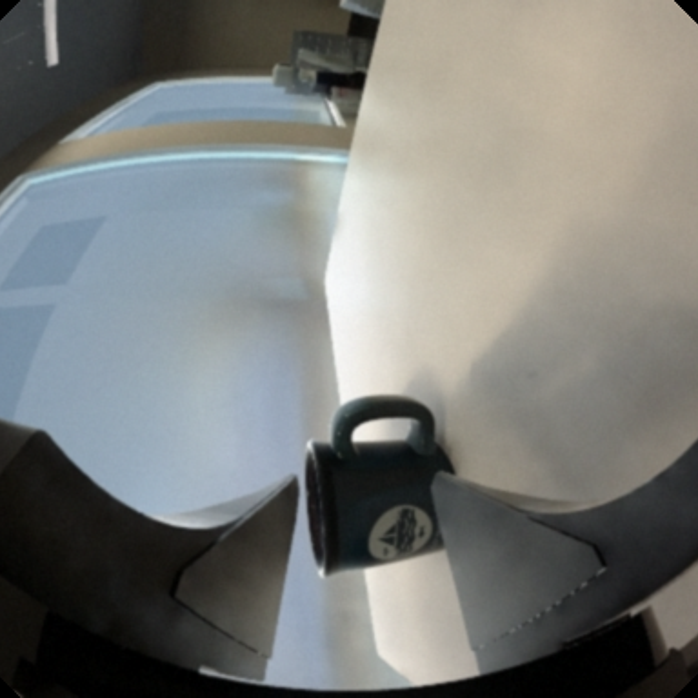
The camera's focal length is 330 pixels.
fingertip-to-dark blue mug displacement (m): right 0.02, down 0.06, forward 0.04
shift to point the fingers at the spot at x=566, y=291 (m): right 0.09, up 0.07
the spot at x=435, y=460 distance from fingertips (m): 0.10
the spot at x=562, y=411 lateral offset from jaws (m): right 0.09
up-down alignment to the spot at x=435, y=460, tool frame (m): down 0.06
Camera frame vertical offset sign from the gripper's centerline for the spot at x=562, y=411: up
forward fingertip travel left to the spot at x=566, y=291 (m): 0.04
